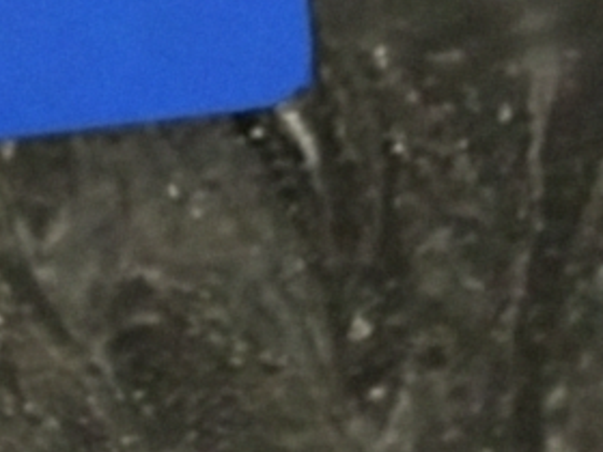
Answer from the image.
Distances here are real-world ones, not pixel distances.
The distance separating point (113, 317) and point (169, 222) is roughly 30 millimetres.
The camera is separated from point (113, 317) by 188 millimetres.
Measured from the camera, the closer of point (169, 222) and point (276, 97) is point (276, 97).
